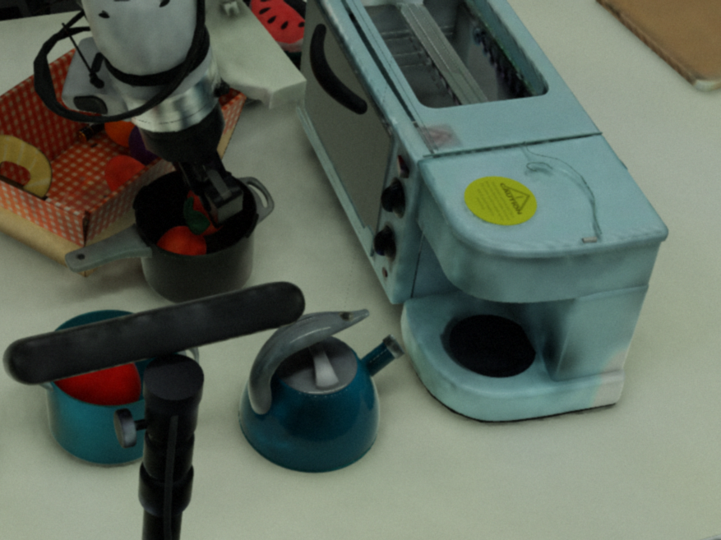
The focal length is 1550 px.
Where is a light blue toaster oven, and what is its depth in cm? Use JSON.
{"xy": [535, 199], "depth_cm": 131.4}
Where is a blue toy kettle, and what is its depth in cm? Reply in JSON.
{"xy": [270, 421], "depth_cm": 132.9}
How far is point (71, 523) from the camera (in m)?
1.28
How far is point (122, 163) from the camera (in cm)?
152.8
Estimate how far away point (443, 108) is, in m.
1.40
